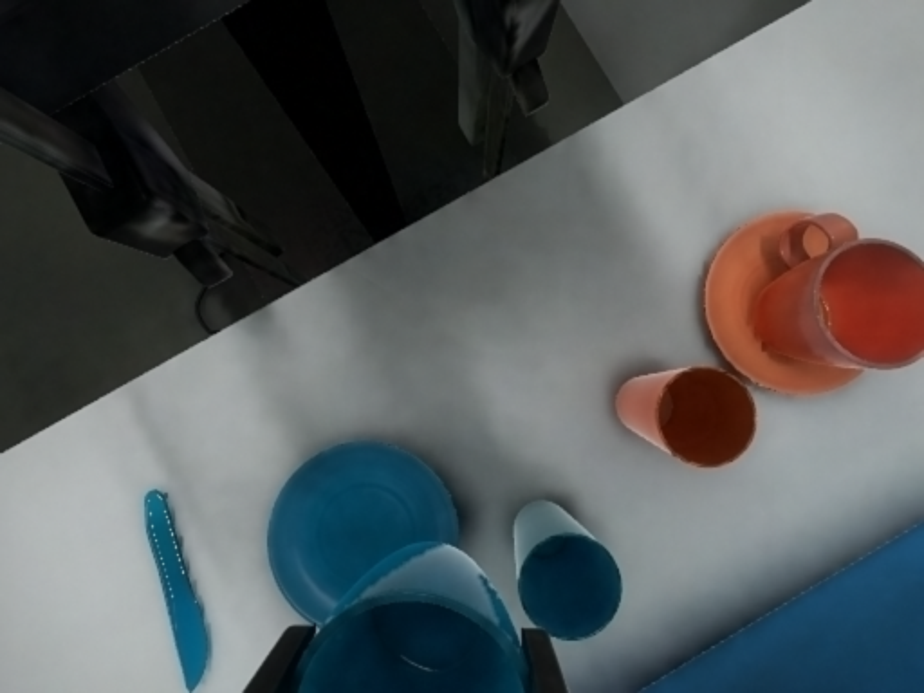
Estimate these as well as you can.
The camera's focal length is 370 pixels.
<question>Can you tell which is nearer the fingertips, the red cup at (x=849, y=280) or the blue utensil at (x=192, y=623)?</question>
<answer>The blue utensil</answer>
<question>Give the vertical distance between the gripper's pointing direction and the small orange cup at (x=683, y=403) in the hand-mounted camera view. [m]</question>
<answer>0.059 meters up</answer>
<question>How far does the arm still need to advance before the fingertips are even with the small orange cup at (x=683, y=403)? [m]</question>
<answer>Approx. 0.087 meters</answer>
<question>How far to the side of the end effector does the small orange cup at (x=683, y=403) lie? [m]</question>
<answer>0.127 meters to the right</answer>
